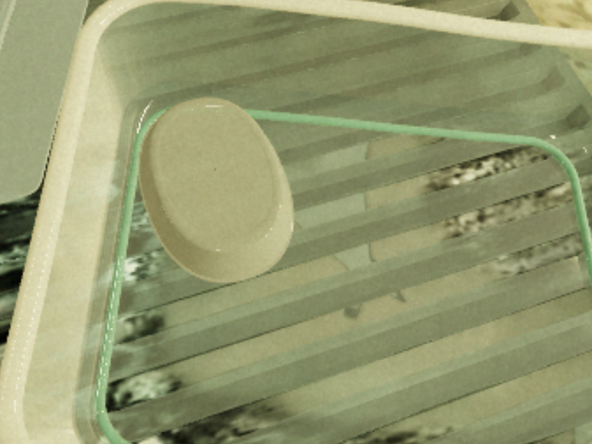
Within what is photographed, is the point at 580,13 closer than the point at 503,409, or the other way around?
the point at 503,409

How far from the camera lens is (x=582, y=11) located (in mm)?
317

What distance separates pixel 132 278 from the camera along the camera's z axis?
0.691 ft

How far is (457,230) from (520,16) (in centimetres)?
11.4

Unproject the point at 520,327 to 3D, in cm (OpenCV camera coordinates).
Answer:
(7.7, 3.6, 22.4)

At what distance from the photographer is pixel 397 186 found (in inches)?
9.41

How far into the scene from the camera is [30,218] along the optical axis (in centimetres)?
21.9

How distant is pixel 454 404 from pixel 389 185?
0.262ft

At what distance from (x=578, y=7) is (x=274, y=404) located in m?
0.25

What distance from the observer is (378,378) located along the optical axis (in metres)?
0.21

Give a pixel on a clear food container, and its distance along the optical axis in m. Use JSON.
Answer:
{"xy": [71, 300], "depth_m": 0.180}

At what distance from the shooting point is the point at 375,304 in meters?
0.22

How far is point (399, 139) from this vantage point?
248 millimetres

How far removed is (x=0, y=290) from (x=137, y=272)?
48mm

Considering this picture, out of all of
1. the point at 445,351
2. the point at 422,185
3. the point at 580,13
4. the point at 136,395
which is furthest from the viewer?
the point at 580,13

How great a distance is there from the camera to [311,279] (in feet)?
0.72

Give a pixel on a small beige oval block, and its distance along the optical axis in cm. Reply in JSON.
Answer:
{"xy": [187, 211], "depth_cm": 20.3}

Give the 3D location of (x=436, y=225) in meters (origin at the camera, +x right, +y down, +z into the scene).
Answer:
(0.051, 0.001, 0.235)
